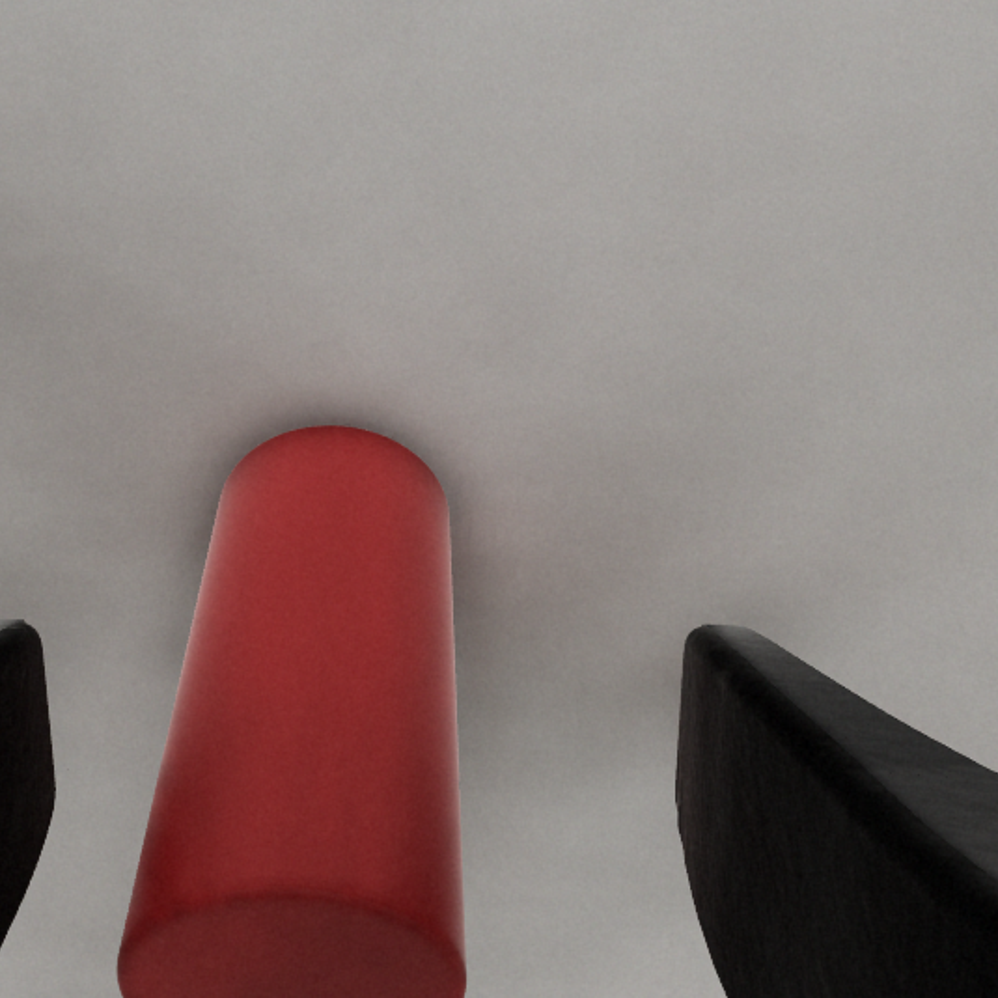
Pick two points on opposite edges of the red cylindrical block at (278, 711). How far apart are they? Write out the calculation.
True size ≈ 2.6 cm
Edge pixels: (171, 711), (457, 711)
Apparent size = 457 - 171 = 286 px
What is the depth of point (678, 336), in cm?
12.3
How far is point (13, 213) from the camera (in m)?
0.115
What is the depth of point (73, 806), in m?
0.169
